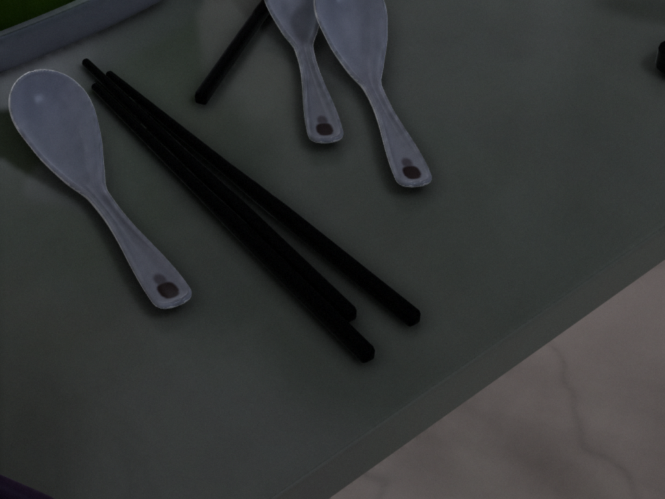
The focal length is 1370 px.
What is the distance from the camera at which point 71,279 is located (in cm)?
60.1

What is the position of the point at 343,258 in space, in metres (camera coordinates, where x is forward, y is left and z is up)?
(0.604, -0.005, -0.004)

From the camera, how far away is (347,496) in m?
1.40

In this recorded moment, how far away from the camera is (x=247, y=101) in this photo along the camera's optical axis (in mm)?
708

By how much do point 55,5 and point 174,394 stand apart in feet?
0.91

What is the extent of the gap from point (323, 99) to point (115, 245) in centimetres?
14.2

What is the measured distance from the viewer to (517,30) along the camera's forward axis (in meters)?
0.77

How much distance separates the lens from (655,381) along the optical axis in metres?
1.54

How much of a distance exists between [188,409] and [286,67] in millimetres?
250

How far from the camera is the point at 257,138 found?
0.68 metres

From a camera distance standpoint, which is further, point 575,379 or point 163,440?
point 575,379

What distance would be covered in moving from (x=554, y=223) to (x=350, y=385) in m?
0.14

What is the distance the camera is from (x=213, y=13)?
77.4 centimetres

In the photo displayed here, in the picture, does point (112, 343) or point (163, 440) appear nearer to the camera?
point (163, 440)

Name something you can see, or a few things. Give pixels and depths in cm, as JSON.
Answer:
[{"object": "white spoon", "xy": [356, 53], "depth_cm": 73.5}, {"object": "black chopstick", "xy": [312, 236], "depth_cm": 61.5}]

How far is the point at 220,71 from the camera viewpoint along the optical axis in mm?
717

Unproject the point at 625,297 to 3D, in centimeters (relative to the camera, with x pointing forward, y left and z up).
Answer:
(165.0, -35.3, -5.7)

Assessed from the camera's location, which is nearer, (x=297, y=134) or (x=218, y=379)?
(x=218, y=379)
